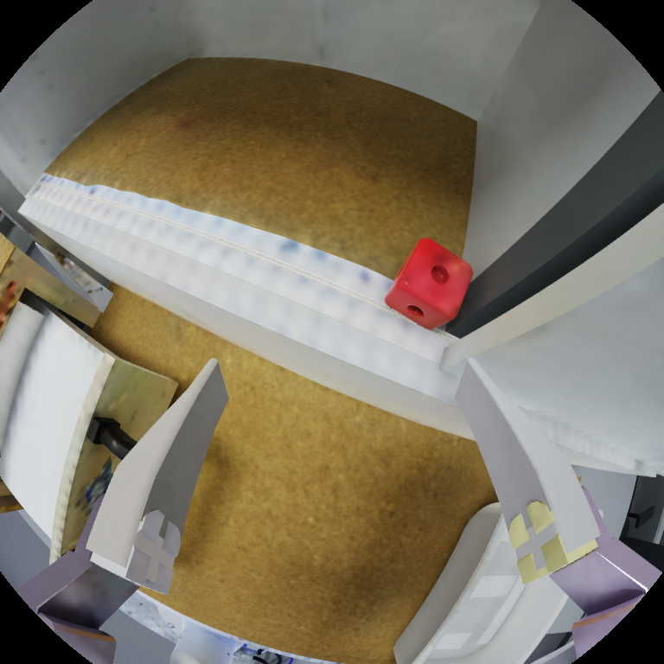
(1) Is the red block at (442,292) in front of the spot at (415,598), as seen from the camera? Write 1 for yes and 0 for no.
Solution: 1
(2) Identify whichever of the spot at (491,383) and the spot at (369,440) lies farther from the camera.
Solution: The spot at (369,440)
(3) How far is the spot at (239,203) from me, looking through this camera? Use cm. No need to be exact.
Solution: 18 centimetres
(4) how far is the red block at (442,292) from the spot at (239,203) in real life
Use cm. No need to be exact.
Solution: 15 centimetres
